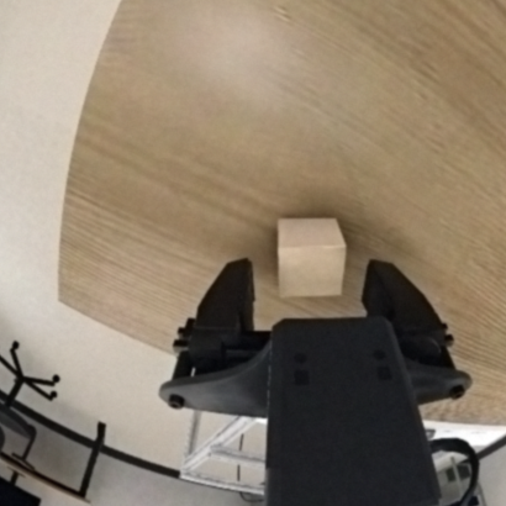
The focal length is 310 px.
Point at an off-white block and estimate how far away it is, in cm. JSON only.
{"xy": [321, 247], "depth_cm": 13.5}
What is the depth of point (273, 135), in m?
0.138
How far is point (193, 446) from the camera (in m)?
0.547
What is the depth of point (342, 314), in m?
0.197
